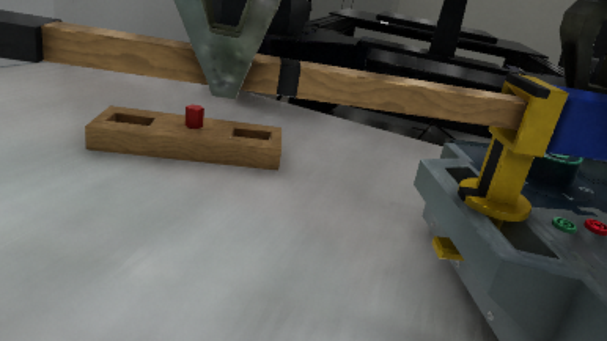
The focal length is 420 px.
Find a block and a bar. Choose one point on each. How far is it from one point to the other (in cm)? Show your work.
Block: at (129, 134), depth ≈ 40.9 cm
Bar: at (33, 40), depth ≈ 17.8 cm
Gap across the image ≈ 8.2 cm
Depth gap = 40.9 − 17.8 = 23.1 cm
Total distance = √(gap across the image² + depth gap²) = √(8.2² + 23.1²) = 24.5 cm
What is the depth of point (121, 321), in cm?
23.7
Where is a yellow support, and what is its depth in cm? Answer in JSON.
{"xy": [510, 170], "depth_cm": 24.2}
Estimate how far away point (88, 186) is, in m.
0.35
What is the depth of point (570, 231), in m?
0.24
